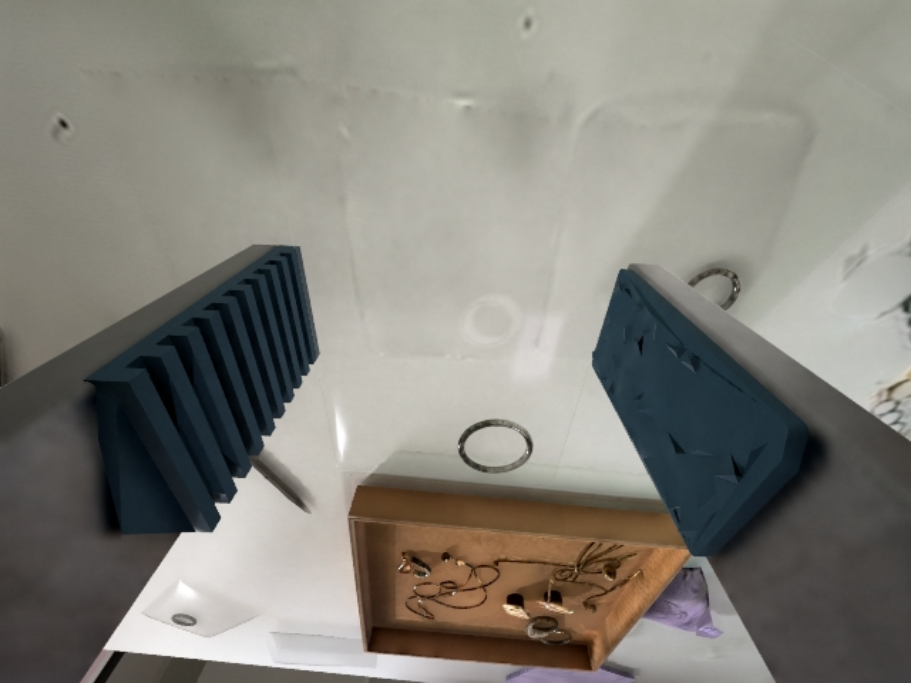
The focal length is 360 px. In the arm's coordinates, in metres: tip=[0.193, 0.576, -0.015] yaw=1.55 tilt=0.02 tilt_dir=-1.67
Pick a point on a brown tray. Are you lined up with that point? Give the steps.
Brown tray: pixel (397, 520)
Spot straight below the gripper: (461, 243)
Offset right in the picture ≈ -0.021 m
Offset up in the picture ≈ -0.123 m
Picture right, in the arm's axes = (cos(yaw), sin(yaw)) = (cos(1.55), sin(1.55)) = (0.021, 1.000)
Picture up, in the arm's axes = (-sin(yaw), cos(yaw)) = (-1.000, 0.021)
Move = offset right × picture right + offset up × picture up = -0.021 × (0.021, 1.000) + (-0.123) × (-1.000, 0.021) = (0.123, -0.024) m
Goal = tip + move = (0.193, 0.576) + (0.123, -0.024) = (0.316, 0.552) m
Length of the move = √(0.123² + (-0.024)²) = 0.125 m
Lined up (within 0.02 m)? 0.125 ≥ 0.02, so no
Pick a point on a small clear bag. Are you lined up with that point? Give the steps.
Small clear bag: pixel (298, 649)
Spot straight below the gripper: (461, 243)
Offset right in the picture ≈ -0.105 m
Offset up in the picture ≈ -0.308 m
Picture right, in the arm's axes = (cos(yaw), sin(yaw)) = (cos(1.55), sin(1.55)) = (0.021, 1.000)
Picture up, in the arm's axes = (-sin(yaw), cos(yaw)) = (-1.000, 0.021)
Move = offset right × picture right + offset up × picture up = -0.105 × (0.021, 1.000) + (-0.308) × (-1.000, 0.021) = (0.306, -0.111) m
Goal = tip + move = (0.193, 0.576) + (0.306, -0.111) = (0.499, 0.465) m
Length of the move = √(0.306² + (-0.111)²) = 0.326 m
Lined up (within 0.02 m)? 0.326 ≥ 0.02, so no
